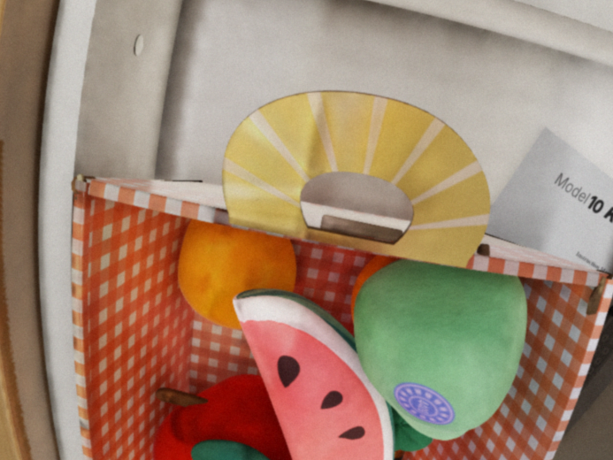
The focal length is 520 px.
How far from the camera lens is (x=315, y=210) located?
218 mm

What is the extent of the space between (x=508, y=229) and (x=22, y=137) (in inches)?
8.73

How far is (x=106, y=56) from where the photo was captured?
15.7cm

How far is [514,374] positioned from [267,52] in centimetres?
17.2

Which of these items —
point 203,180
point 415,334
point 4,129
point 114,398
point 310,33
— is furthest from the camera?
point 203,180

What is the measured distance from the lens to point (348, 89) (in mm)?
234

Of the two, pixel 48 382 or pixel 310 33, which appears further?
pixel 310 33

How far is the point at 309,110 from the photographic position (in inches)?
5.20

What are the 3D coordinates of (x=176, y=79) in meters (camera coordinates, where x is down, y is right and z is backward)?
(-0.069, -0.063, -0.235)

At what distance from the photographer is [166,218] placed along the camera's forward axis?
0.681ft

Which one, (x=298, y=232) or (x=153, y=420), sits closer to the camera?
(x=298, y=232)

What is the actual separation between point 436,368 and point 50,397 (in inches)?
5.77

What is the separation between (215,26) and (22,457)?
198mm

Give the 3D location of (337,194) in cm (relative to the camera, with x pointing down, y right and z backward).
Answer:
(-1.7, 1.5, -25.0)

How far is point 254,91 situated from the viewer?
0.235 metres

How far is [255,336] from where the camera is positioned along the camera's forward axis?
0.198m

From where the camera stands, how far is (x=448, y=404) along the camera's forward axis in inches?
6.23
